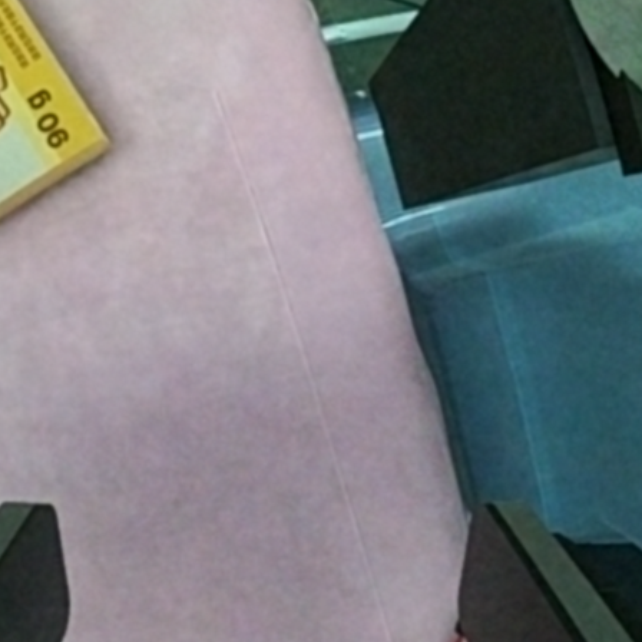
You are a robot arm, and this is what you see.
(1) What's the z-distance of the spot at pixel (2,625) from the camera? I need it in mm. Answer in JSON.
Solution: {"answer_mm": 62}
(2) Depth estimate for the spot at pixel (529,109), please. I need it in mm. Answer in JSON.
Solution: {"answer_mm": 346}
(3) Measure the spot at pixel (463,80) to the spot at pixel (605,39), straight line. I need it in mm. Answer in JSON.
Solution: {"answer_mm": 169}
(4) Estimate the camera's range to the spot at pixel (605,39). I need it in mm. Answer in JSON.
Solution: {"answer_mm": 260}
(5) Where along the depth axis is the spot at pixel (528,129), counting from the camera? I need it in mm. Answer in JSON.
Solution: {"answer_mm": 356}
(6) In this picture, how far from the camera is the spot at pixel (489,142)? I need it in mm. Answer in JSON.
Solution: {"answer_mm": 415}
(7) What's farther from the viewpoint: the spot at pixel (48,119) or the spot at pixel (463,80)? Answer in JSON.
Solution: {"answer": "spot at pixel (463,80)"}
